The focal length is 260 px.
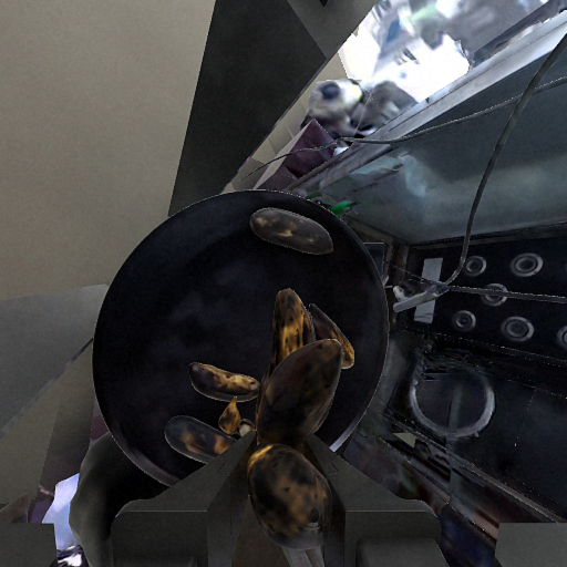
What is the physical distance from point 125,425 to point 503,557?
0.24m

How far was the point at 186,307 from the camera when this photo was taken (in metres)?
0.23

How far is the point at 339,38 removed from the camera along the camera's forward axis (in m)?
0.30

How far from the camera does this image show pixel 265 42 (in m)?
0.32

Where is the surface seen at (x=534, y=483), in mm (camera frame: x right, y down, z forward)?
(807, 643, 824)

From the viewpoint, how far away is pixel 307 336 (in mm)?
148

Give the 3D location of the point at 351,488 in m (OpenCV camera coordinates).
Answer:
(0.023, 0.069, 0.086)

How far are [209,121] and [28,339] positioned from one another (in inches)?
19.06

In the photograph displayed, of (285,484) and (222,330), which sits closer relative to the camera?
(285,484)

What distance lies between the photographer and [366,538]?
0.08 metres

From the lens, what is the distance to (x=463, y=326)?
1108 millimetres

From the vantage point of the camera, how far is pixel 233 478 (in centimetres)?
10.0

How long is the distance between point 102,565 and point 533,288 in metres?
1.35

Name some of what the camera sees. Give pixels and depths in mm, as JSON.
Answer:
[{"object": "curved elongated food", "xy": [198, 374], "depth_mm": 223}, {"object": "elongated grey food", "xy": [279, 226], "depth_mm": 235}, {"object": "slanting cable", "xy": [537, 76], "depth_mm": 187}]

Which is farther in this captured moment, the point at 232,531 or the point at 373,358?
the point at 373,358

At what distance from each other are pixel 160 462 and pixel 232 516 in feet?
0.53

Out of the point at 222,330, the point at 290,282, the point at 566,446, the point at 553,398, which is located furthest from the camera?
the point at 553,398

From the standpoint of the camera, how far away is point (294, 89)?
351mm
